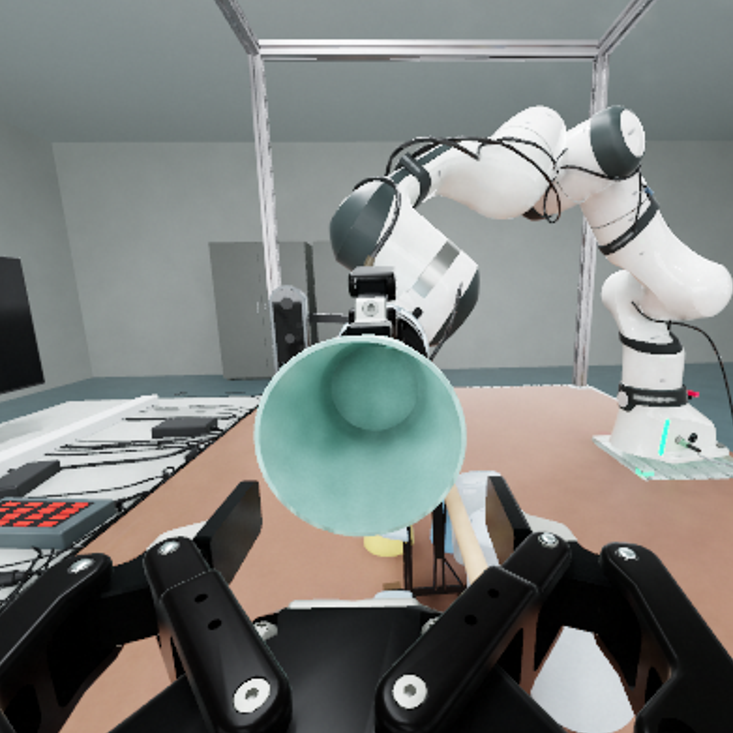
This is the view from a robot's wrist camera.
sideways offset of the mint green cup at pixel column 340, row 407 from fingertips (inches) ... left 0.9
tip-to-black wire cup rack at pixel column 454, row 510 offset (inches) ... right 2.1 / down 3.8 / forward 5.2
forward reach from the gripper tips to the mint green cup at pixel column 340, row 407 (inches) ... 2.1
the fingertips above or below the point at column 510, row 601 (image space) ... above
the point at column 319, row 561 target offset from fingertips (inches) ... left 4.1 / down 11.2 / forward 12.4
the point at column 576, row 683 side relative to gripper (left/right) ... right
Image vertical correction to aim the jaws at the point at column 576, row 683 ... down
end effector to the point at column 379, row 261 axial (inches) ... 10.7
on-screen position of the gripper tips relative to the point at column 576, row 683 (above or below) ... above
